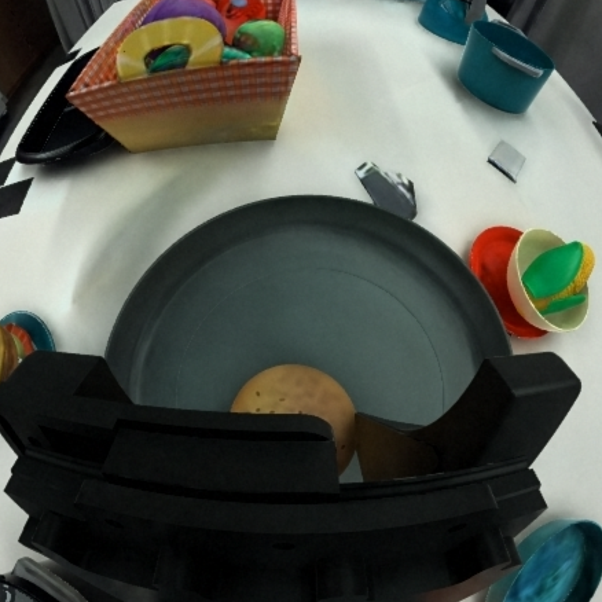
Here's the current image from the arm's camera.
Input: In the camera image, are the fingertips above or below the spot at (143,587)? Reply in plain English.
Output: The fingertips appear above the spot at (143,587) in the camera image.
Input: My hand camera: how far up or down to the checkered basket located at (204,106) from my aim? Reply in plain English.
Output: Estimate: 0.153 meters up.
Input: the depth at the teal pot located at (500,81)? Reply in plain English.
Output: Maybe 0.272 meters.
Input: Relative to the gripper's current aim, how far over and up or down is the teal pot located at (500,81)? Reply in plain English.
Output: Move the gripper 0.236 meters right and 0.214 meters up.
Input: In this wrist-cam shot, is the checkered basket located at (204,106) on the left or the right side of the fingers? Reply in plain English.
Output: That's left.
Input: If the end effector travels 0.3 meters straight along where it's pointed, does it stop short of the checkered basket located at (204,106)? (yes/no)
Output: No
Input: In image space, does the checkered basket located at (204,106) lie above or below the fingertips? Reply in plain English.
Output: In the image, the checkered basket located at (204,106) is above the fingertips.
